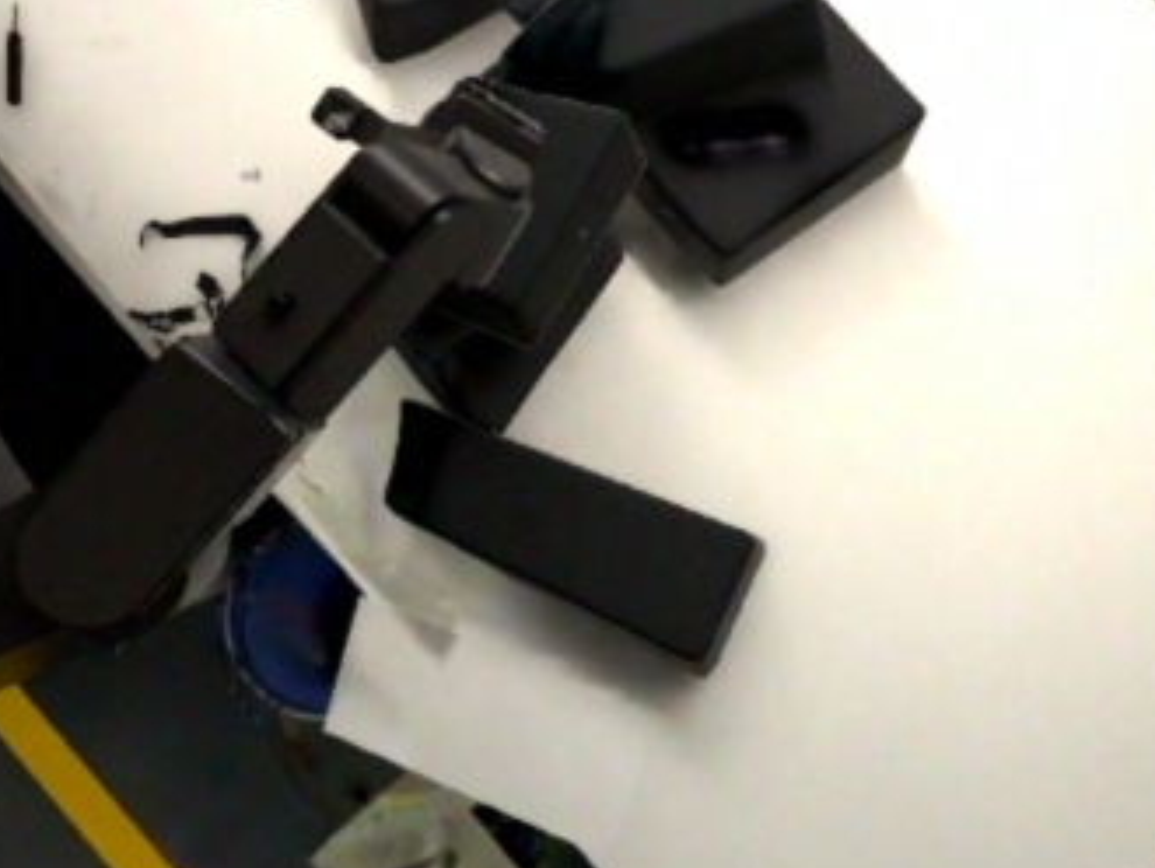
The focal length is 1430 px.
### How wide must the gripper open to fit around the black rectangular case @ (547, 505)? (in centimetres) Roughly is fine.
I'd put it at 11 cm.

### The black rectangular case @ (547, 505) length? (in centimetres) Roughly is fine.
That's around 33 cm.

